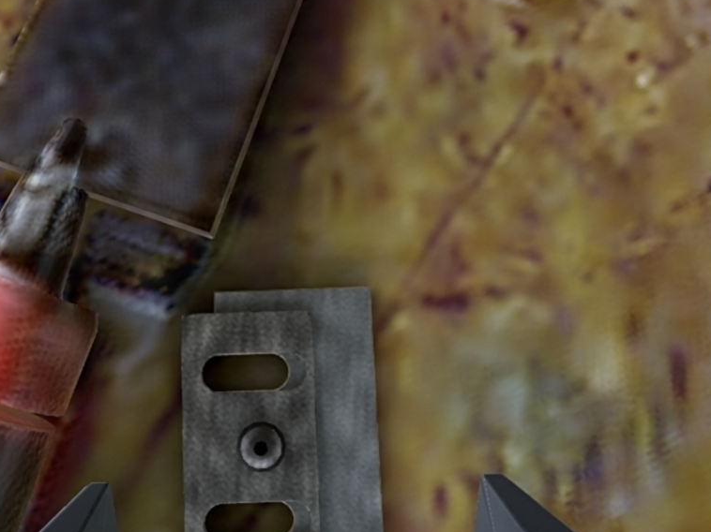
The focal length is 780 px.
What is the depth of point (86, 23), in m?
0.141
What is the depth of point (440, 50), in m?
0.154
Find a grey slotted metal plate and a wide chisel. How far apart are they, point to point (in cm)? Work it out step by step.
Grey slotted metal plate: pixel (240, 452), depth: about 13.8 cm
Wide chisel: pixel (131, 96), depth: about 13.8 cm
Gap across the image: about 6.6 cm
Depth gap = 13.8 - 13.8 = 0.0 cm
Total distance = sqrt(gap across the image^2 + depth gap^2) = sqrt(6.6^2 + 0.0^2) = 6.6 cm
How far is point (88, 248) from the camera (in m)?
0.149
